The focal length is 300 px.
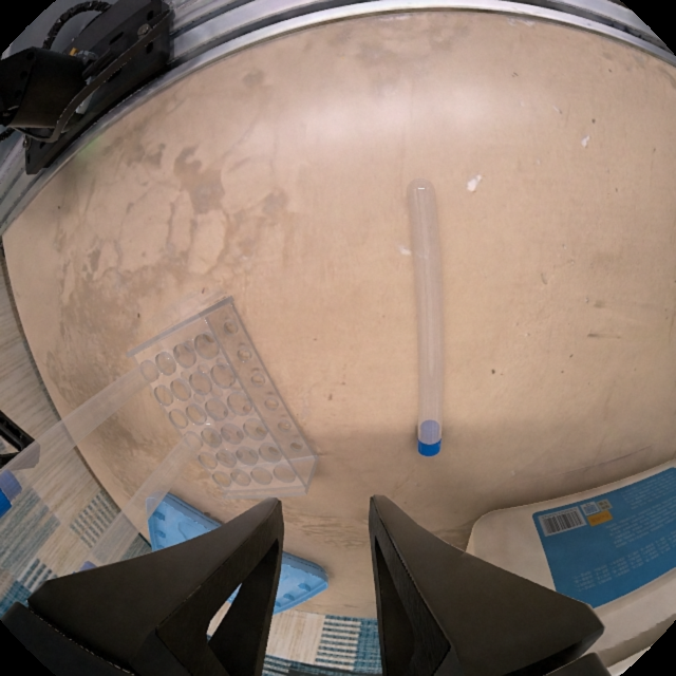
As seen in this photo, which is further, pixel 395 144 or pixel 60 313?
pixel 60 313

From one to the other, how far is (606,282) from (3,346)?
65.8 cm

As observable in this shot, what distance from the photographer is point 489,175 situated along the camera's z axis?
0.126 metres

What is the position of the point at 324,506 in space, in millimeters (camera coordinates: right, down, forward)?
(-12, 147, 236)

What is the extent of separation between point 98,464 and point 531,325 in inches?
20.41

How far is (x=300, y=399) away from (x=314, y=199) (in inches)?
4.87

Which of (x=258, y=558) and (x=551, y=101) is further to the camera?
(x=551, y=101)

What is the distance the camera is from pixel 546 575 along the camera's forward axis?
0.128 metres

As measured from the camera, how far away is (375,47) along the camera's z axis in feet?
0.352

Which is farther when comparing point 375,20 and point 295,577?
point 295,577

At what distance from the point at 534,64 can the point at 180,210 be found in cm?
22.9

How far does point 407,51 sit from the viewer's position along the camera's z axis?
10.6 cm

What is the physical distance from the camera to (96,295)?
198mm

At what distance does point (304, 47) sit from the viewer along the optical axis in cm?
11.2

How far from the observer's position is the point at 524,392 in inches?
6.53

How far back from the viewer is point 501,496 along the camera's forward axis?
0.202m

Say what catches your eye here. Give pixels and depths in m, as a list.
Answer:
- clear test tube rack (274, 481): 0.184 m

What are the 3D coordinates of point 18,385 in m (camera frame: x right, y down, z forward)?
(-0.475, 0.070, 0.266)
